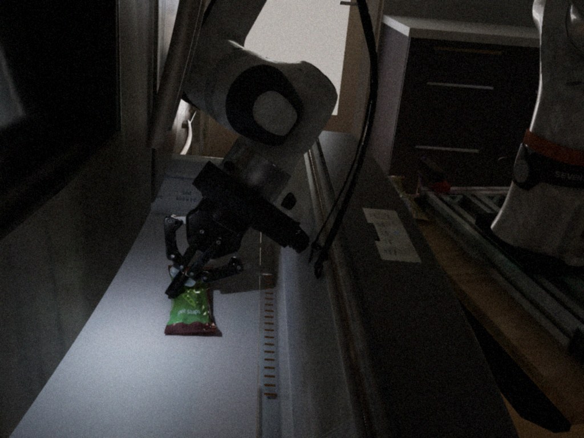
<question>Of point 408,417 and point 163,193, is the latter farther from the camera?
[A] No
[B] Yes</question>
<answer>[B] Yes</answer>
<question>Point 461,193 from point 408,417, distance?
[A] 755 millimeters
[B] 1109 millimeters</question>
<answer>[A] 755 millimeters</answer>
<question>Is the gap between the camera and point 473,301 smaller than 2000 millimeters?
[A] Yes
[B] No</question>
<answer>[A] Yes</answer>
<question>Point 461,193 is further than point 138,317 by how much?
[A] 353 millimeters
[B] 717 millimeters</question>
<answer>[A] 353 millimeters</answer>
<question>Estimate the real-world distance between point 163,193 and point 49,228.
[A] 1068 millimeters
[B] 681 millimeters
[C] 1677 millimeters</question>
<answer>[B] 681 millimeters</answer>
<question>How far back from the lens is point 319,175?
[A] 1860 millimeters
[B] 919 millimeters
[C] 454 millimeters
[D] 225 millimeters</question>
<answer>[B] 919 millimeters</answer>
